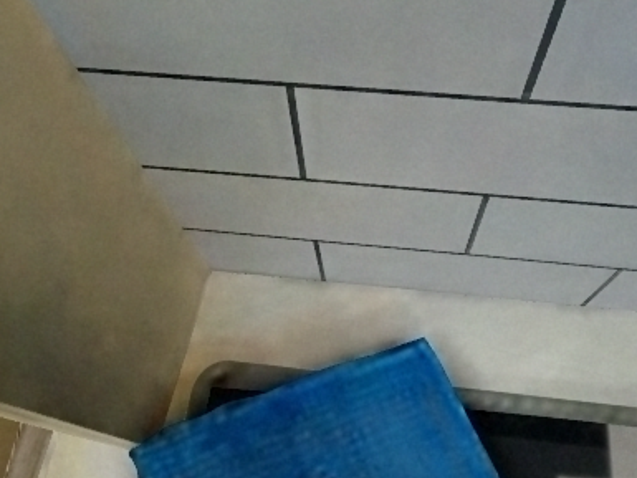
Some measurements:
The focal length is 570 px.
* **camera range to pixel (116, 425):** 167 mm
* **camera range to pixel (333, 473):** 176 mm
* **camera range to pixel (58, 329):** 133 mm
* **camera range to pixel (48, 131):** 121 mm
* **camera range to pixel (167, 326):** 192 mm
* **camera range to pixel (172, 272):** 190 mm
